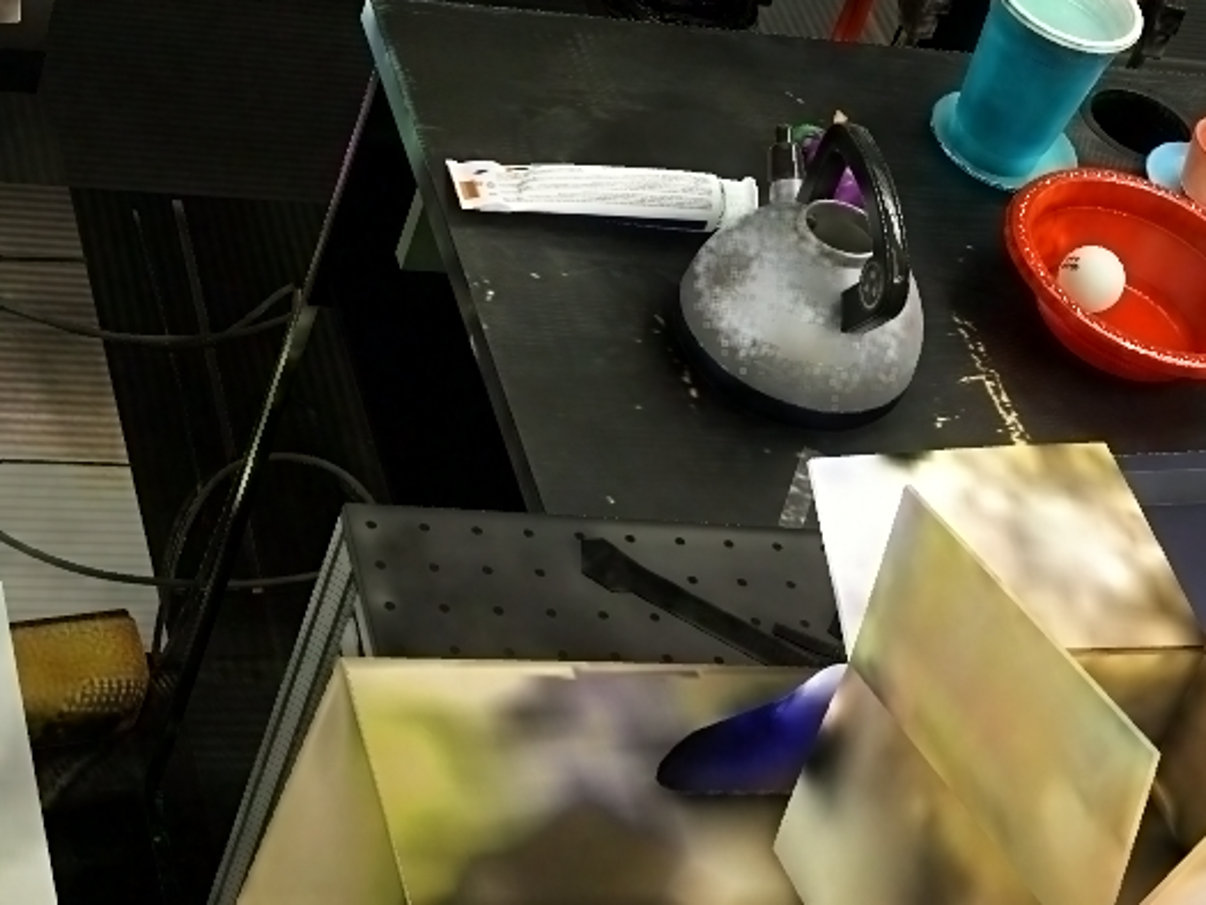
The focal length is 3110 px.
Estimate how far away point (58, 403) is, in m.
2.623
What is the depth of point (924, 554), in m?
1.045
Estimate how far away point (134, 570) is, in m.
2.508
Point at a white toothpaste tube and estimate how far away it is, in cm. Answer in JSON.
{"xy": [575, 194], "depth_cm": 175.9}
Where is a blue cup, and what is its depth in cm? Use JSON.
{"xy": [1067, 3], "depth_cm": 194.6}
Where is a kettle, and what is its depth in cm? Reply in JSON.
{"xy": [750, 313], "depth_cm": 167.3}
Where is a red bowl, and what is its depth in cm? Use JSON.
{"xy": [1165, 322], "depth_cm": 189.3}
